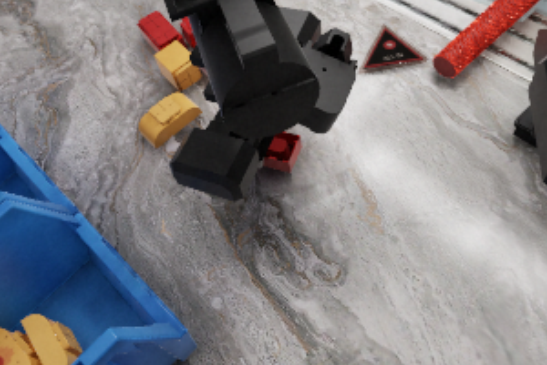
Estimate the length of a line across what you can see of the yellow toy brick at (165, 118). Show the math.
True span ≈ 6.1 cm
Edges: (144, 136), (189, 100)
Span in pixels = √((189 - 144)² + (136 - 100)²) = 58 px
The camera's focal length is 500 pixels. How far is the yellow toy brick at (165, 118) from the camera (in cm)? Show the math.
Depth = focal length × true span / span in pixels = 500 × 6.1 / 58 = 52.6 cm
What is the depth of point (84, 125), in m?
0.571
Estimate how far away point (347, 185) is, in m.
0.461
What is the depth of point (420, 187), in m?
0.445
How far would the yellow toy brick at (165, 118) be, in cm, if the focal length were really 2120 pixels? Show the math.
Depth = focal length × true span / span in pixels = 2120 × 6.1 / 58 = 223.0 cm
